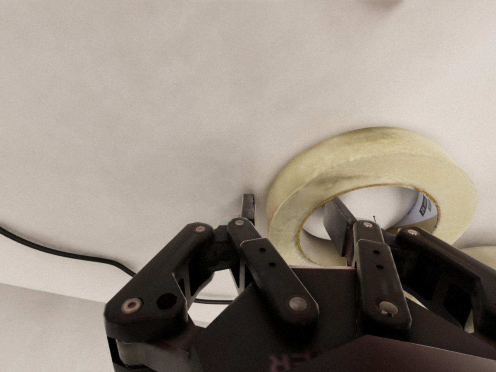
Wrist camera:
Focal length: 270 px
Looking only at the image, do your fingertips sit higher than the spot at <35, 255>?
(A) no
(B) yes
(B)

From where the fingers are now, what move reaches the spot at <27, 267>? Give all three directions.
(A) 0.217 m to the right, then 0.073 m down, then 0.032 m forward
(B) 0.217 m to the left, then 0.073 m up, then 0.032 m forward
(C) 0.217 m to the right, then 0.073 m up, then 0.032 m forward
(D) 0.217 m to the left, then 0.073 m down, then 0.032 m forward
(D)

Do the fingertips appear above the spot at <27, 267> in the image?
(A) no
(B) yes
(B)

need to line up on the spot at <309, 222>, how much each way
0.018 m to the right, then 0.015 m down

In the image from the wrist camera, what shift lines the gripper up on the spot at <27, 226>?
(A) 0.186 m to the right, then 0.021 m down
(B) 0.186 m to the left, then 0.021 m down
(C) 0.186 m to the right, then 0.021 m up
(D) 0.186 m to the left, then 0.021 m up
(B)

